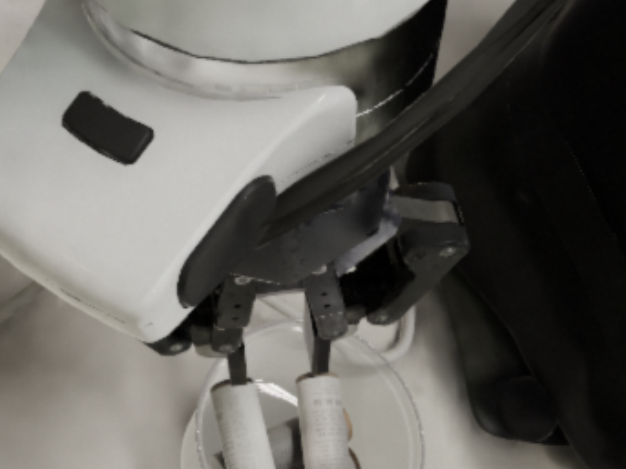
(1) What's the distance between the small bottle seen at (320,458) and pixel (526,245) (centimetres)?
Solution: 18.1
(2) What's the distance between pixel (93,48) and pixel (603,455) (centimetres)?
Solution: 43.2
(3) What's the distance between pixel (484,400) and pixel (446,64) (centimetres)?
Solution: 25.9
